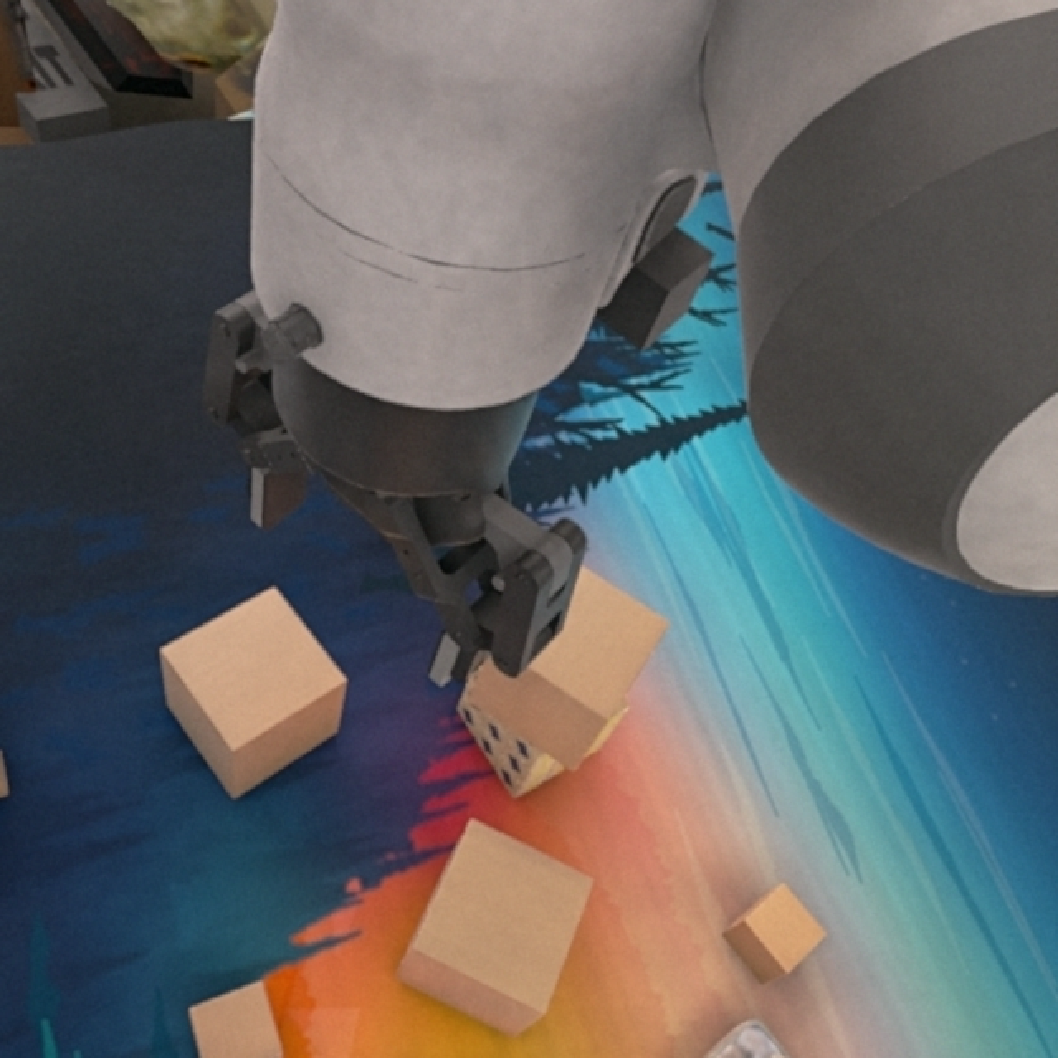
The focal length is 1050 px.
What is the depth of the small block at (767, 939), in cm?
51.9
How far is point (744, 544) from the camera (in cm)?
65.6
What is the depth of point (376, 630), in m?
0.566
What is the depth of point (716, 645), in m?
0.610
